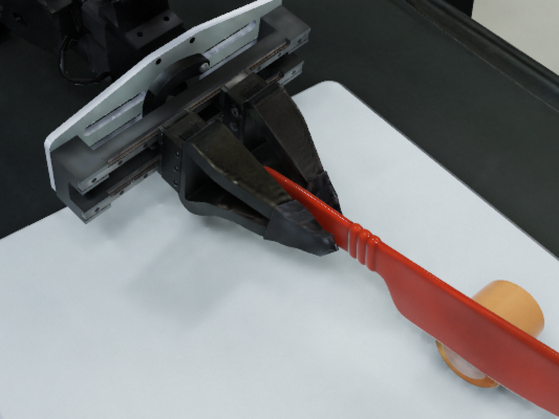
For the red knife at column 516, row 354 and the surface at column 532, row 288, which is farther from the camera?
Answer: the surface at column 532, row 288
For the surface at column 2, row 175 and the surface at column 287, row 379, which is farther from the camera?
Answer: the surface at column 2, row 175
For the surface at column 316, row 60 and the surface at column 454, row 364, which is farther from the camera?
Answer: the surface at column 316, row 60
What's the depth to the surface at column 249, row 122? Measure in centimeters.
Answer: 42.1 centimeters
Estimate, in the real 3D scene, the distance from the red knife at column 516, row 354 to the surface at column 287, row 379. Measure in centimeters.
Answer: 11.2 centimeters
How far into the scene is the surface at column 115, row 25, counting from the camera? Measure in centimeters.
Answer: 40.3 centimeters
